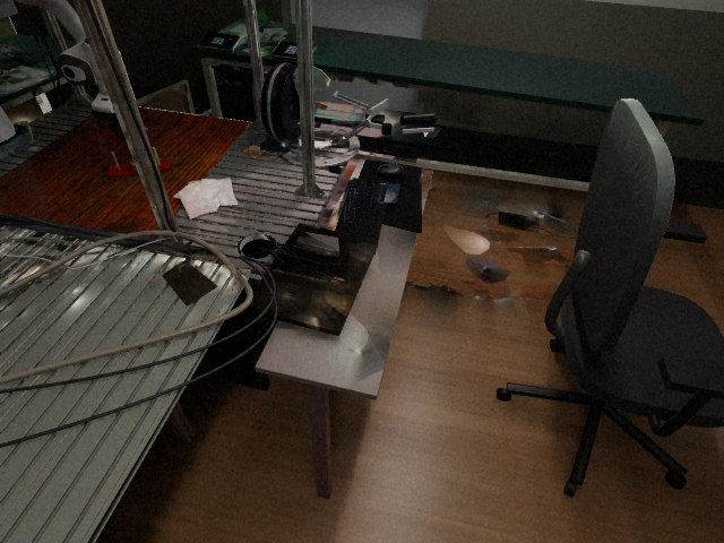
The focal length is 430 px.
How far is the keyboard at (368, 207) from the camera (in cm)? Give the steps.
True size ≈ 12.9 cm
Edges: (343, 202), (384, 211)
Size in pixels = √((384 − 343)² + (211 − 202)²) = 42 px
Depth = focal length × true size ÷ size in pixels = 430 × 12.9 ÷ 42 = 132.1 cm
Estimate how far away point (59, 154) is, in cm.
145.4
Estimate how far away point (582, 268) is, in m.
1.162
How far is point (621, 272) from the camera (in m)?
0.945
